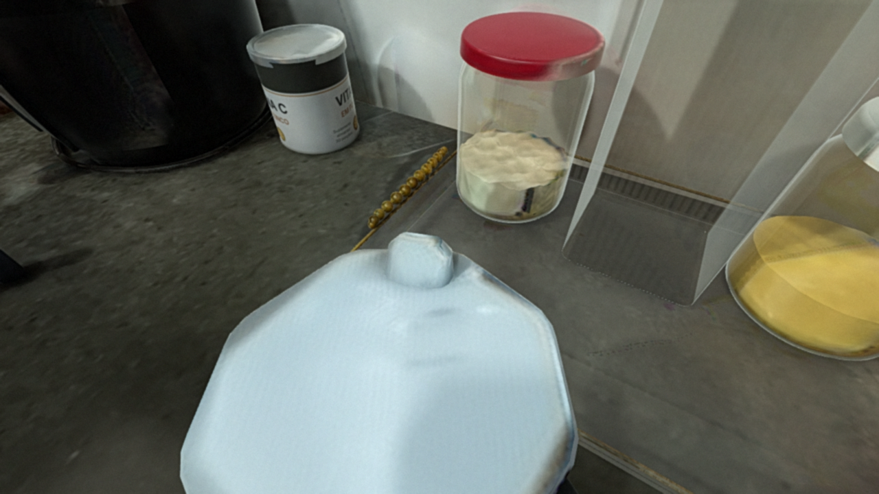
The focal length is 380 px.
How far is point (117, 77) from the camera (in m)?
0.34
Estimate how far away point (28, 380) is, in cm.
25.3
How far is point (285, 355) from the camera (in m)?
0.09
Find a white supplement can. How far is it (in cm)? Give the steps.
Location: (305, 114)
Edges: (300, 62), (318, 153)
Size in pixels = √((318 − 300)² + (153 − 62)²) = 93 px
Actual size ≈ 9.8 cm
Distance from the camera = focal length × actual size ÷ size in pixels = 380 × 9.8 ÷ 93 = 40.0 cm
